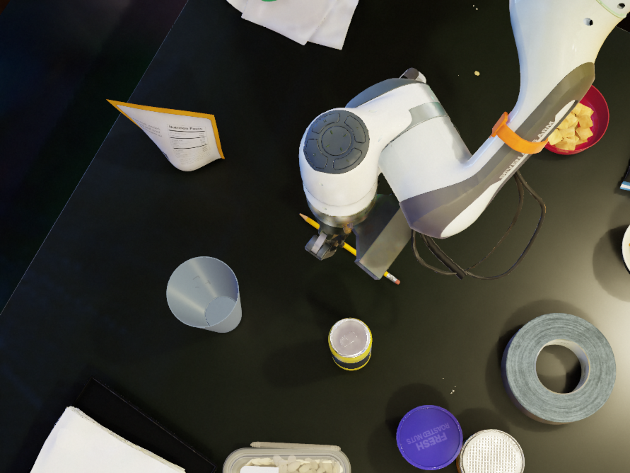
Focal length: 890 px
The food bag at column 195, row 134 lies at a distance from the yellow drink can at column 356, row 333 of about 0.36 metres.
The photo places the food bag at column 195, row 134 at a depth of 1.24 metres.
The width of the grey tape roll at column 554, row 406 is 0.15 metres.
